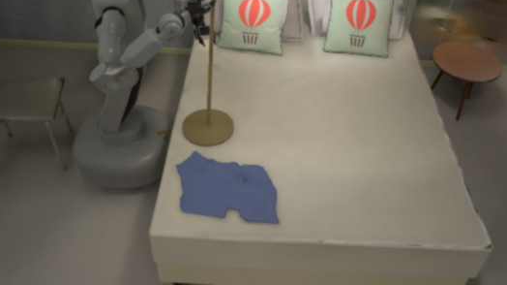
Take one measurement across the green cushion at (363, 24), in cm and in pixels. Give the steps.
Actual size ≈ 40.4 cm
Endpoints: (329, 20), (389, 28)
Apparent size = √((389 − 329)² + (28 − 20)²) = 61 px
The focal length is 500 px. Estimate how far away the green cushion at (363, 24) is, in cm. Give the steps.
Depth = focal length × actual size / apparent size = 500 × 40.4 / 61 = 331.1 cm
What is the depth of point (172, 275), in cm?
241.9
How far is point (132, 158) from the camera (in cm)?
285.9
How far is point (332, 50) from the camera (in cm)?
333.5
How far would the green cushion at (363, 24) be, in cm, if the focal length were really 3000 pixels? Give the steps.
Depth = focal length × actual size / apparent size = 3000 × 40.4 / 61 = 1986.9 cm
